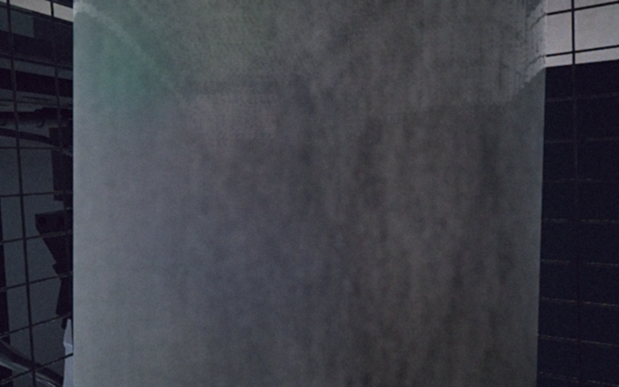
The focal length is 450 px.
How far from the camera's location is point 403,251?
48mm

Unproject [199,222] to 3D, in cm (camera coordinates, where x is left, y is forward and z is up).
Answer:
(1.2, 4.8, -0.3)

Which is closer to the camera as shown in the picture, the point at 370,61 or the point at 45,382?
the point at 370,61

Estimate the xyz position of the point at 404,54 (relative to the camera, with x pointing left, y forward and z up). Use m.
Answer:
(-0.010, 0.046, 0.014)

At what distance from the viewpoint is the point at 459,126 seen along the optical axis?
0.049 meters

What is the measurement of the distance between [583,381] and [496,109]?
0.418ft

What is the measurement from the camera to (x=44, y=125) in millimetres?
256

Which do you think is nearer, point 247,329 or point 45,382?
point 247,329

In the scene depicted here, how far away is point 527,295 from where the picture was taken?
0.060 m

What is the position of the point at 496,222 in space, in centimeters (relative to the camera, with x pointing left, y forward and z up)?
(-2.2, 5.3, -0.4)

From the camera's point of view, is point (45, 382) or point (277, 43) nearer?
point (277, 43)

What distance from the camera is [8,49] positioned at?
0.195 meters

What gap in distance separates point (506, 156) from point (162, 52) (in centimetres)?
4.1

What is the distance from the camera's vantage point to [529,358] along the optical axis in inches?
2.44

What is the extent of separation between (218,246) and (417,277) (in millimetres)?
22

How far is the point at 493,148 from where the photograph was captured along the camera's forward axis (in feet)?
0.171

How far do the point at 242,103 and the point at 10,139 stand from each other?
20.2cm

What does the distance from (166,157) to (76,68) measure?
0.025m

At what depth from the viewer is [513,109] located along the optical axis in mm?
54

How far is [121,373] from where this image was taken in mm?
54
